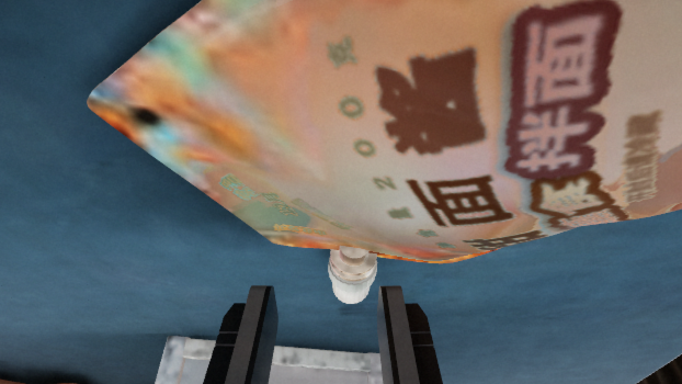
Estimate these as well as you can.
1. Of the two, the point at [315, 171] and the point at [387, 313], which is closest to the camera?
point at [315, 171]
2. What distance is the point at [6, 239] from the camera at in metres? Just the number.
0.147
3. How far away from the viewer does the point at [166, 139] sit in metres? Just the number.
0.094
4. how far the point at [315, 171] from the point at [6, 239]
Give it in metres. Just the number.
0.138
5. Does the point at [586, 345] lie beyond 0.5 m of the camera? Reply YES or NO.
NO
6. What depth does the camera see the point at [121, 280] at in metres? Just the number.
0.173
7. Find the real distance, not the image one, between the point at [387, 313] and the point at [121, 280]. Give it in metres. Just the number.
0.128
